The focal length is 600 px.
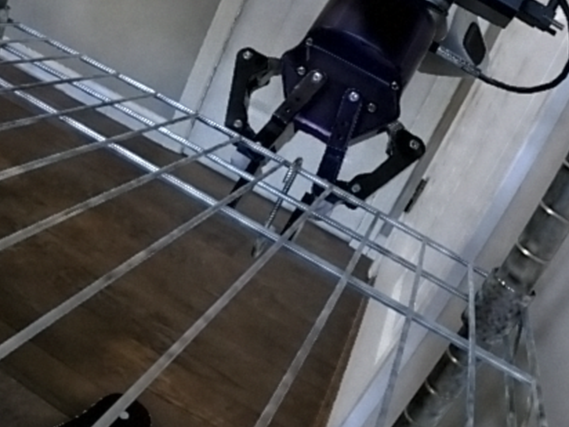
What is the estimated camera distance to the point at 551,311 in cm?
32.1

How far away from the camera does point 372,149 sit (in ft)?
5.726

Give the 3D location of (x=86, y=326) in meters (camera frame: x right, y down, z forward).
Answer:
(-0.351, 0.200, 1.003)

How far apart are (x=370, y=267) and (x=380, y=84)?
4.667 ft

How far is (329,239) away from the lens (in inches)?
70.93

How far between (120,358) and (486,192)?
0.652 m

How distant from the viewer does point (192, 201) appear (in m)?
1.632

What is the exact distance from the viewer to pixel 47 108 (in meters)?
0.268

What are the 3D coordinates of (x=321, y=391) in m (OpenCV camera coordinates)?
(0.072, 0.349, 1.132)

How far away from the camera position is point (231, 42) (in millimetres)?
1764

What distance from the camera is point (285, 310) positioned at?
1343 millimetres

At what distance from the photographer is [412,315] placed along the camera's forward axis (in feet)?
0.772

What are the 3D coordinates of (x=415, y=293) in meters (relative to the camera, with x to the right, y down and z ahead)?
(0.057, 0.035, 0.254)

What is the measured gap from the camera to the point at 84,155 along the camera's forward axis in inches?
62.60
